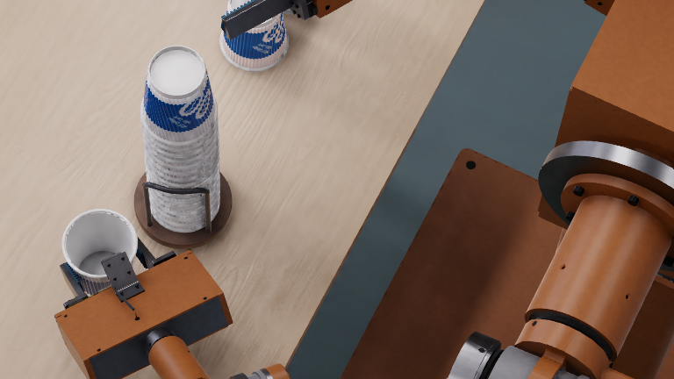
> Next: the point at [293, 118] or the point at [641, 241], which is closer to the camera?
point at [641, 241]
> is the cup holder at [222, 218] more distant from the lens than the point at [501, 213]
No
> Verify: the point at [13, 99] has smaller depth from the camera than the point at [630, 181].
No
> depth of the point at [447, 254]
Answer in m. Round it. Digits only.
3.0
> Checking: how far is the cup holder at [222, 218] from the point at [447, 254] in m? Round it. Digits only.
0.5
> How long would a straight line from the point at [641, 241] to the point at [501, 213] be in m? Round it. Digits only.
1.1
